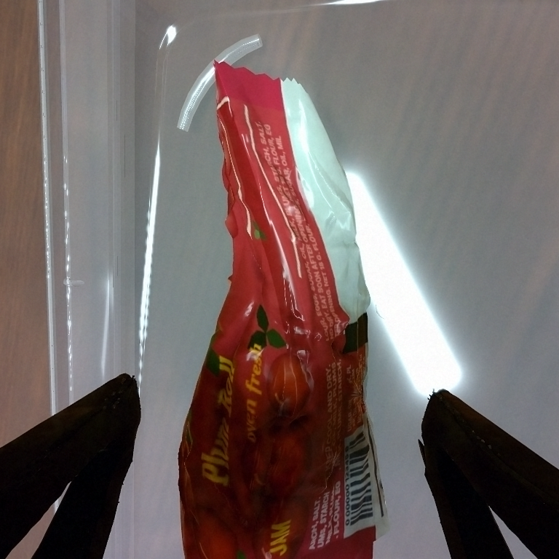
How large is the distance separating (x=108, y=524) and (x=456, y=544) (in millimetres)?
71

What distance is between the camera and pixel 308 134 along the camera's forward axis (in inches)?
3.68

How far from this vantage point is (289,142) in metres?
0.095

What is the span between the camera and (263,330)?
0.306ft

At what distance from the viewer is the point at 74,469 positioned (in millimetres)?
67

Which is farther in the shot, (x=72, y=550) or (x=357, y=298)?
(x=357, y=298)

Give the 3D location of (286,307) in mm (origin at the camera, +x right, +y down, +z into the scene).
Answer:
(2, 7, 93)

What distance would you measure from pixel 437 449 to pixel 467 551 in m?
0.018

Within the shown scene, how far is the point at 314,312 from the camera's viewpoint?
3.73 inches

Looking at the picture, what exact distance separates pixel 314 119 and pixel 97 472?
9.1 centimetres

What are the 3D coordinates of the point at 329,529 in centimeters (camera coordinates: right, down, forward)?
(1.3, 6.6, 10.4)

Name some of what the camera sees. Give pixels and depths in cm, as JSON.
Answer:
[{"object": "red candy wrapper", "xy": [292, 361], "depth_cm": 9.1}]

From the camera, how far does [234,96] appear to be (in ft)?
0.296

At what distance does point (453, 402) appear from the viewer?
8.4cm

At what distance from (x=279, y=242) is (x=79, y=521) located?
69 mm

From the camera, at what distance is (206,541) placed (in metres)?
0.096
